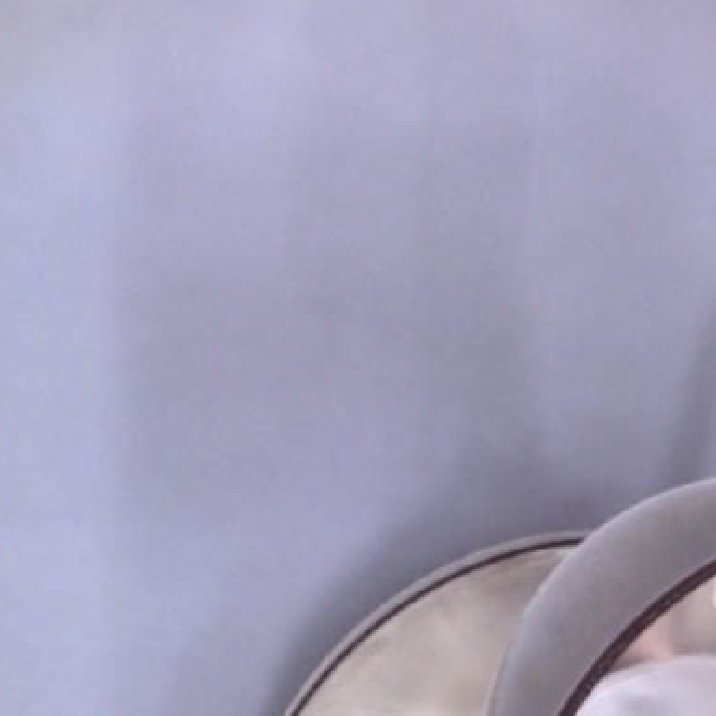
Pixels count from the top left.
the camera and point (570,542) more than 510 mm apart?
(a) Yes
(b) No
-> (b) No
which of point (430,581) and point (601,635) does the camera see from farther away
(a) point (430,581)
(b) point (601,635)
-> (a) point (430,581)
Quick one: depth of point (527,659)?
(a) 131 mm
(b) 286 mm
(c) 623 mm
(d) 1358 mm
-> (a) 131 mm
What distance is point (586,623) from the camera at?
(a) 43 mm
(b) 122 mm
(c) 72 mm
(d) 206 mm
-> (b) 122 mm
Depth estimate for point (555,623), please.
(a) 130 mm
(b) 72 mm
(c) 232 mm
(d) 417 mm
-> (a) 130 mm
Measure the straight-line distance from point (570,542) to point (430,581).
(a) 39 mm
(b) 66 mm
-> (a) 39 mm
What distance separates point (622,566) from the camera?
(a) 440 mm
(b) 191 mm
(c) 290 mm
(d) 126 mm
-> (d) 126 mm
